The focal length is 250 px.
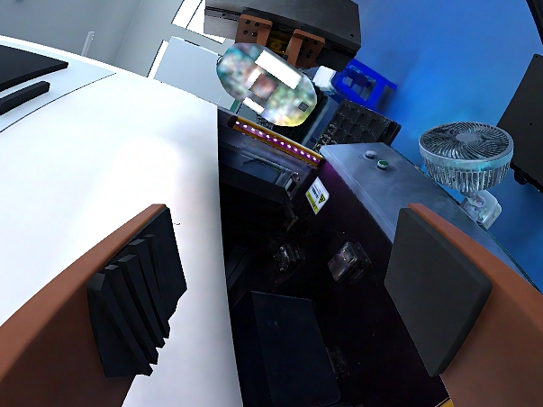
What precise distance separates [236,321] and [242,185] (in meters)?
0.321

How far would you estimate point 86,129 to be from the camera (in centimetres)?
22.1

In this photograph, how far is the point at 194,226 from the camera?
0.203 m

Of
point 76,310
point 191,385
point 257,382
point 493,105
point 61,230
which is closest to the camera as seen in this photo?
point 76,310

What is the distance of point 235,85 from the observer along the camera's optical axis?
152 mm

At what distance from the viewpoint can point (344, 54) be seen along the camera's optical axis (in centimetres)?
20.0

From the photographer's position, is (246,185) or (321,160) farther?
(321,160)

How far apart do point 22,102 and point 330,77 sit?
1805 millimetres

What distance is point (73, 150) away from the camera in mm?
185

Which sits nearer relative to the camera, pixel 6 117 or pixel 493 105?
pixel 6 117

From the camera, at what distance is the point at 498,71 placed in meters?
0.960

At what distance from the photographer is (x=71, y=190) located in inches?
6.01

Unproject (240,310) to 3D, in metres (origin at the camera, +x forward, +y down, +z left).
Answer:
(0.368, 0.164, 0.048)

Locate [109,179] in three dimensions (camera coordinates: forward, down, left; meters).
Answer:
(0.187, -0.020, 0.138)

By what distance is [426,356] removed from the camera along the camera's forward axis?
41 mm

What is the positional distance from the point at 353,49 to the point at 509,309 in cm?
23.6

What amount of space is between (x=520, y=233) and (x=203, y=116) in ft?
4.402

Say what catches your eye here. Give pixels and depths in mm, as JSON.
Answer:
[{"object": "yellow light curtain post", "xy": [262, 139], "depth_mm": 606}, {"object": "round fan", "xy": [484, 164], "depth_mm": 298}]
